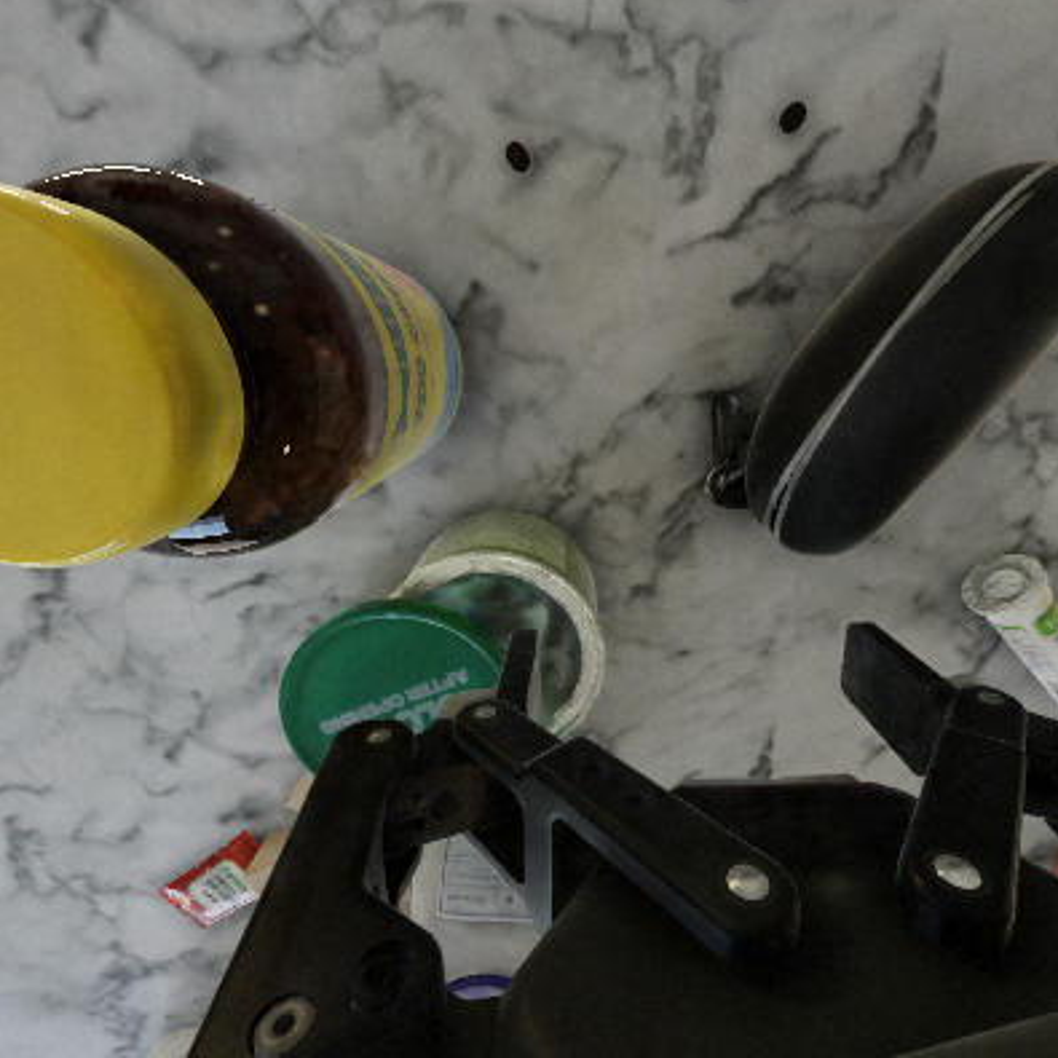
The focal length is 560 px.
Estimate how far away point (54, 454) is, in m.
0.081
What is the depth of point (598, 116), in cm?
21.0
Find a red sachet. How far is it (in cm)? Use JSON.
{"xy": [210, 885], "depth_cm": 29.7}
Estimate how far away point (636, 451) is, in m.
0.248
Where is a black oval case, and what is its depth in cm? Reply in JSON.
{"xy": [954, 312], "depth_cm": 16.8}
